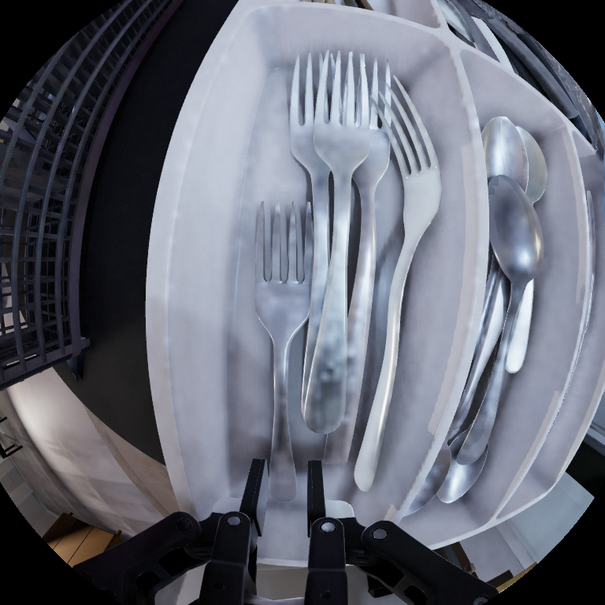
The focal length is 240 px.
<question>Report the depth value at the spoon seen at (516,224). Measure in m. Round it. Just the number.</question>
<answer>0.08</answer>
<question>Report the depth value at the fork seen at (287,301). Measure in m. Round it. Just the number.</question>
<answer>0.10</answer>
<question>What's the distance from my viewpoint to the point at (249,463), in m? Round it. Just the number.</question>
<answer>0.11</answer>
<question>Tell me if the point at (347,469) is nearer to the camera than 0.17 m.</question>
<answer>yes</answer>
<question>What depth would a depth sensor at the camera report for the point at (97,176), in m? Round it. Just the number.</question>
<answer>0.10</answer>
